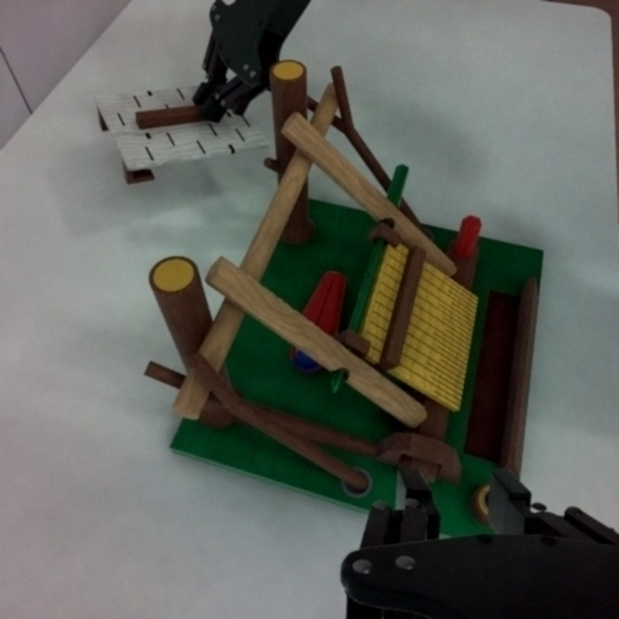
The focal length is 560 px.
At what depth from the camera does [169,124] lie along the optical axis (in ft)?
1.515

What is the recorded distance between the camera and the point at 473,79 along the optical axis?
0.623 meters

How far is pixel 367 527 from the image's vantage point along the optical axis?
155 millimetres

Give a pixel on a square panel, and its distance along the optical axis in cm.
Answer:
(147,134), 45.1 cm

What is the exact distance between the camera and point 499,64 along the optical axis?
63.9 centimetres

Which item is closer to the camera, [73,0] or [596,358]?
[596,358]

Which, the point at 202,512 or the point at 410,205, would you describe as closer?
the point at 202,512

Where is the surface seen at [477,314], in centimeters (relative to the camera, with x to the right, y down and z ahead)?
(13.1, 0.4, 43.2)

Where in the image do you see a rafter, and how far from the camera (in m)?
(382, 210), 0.386 m

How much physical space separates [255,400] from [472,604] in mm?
290

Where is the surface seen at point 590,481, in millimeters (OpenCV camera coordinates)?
(190, 116, 375)

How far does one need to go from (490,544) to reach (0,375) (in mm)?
399

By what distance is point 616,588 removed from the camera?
120 mm

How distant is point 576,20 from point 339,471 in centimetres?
65.2

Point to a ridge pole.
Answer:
(291,177)

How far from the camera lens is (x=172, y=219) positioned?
1.672 ft

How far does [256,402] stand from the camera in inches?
15.46

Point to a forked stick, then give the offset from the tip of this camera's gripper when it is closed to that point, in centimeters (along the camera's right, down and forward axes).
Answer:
[299, 444], offset (-5.6, 1.3, 12.7)

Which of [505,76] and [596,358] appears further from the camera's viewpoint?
[505,76]

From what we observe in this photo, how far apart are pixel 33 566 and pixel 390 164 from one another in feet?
1.450

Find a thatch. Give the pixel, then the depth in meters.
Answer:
(430, 318), 0.381 meters

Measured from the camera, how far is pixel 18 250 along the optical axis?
49.0 cm
